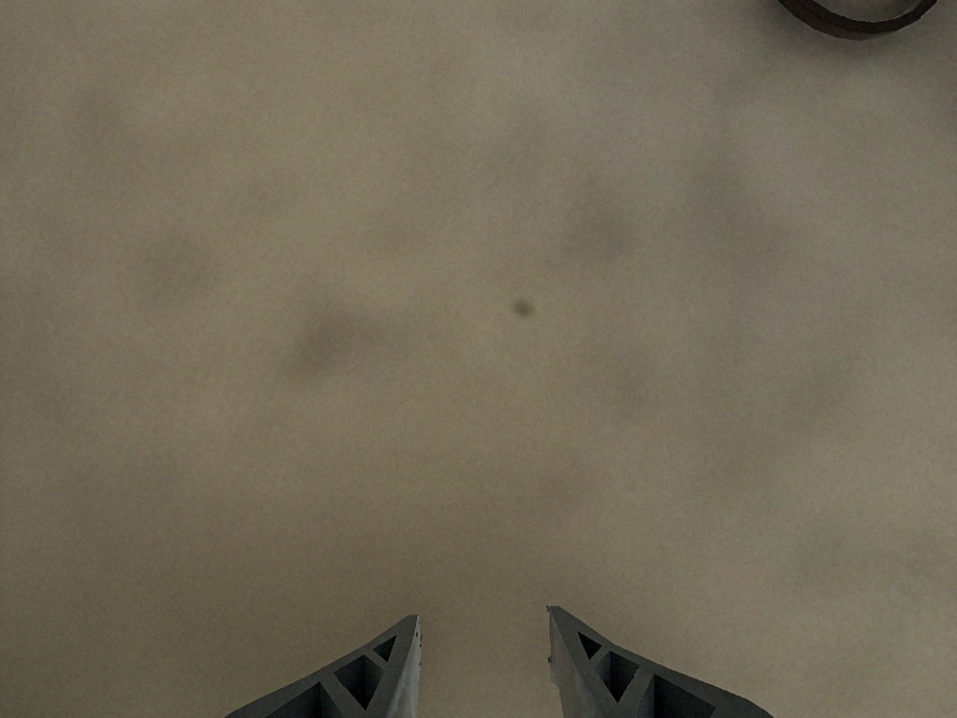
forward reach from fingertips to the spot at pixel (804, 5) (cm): 3.0
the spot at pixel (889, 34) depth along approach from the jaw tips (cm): 3.3
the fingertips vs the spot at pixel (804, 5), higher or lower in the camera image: lower
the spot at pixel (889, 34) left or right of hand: right
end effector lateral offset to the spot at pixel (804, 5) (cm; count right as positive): +5.1
